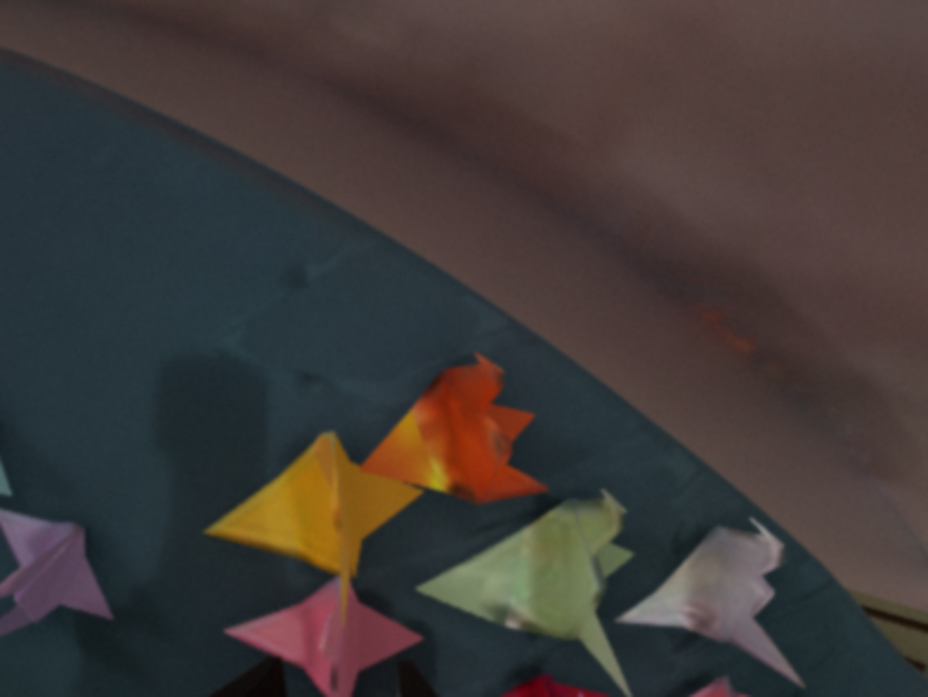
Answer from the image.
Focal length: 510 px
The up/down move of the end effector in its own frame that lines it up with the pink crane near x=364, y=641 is 0.01 m down.
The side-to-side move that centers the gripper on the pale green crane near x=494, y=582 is 0.04 m right.
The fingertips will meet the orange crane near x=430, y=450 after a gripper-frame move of 0.02 m right, 0.04 m up and 0.04 m forward.
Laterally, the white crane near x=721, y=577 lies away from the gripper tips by 0.11 m right.
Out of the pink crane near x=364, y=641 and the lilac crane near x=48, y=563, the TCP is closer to the pink crane.
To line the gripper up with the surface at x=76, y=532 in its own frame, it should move 0.08 m left and 0.02 m up.
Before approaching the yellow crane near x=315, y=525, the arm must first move 0.01 m left and 0.02 m up.
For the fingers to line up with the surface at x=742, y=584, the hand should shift 0.11 m right.
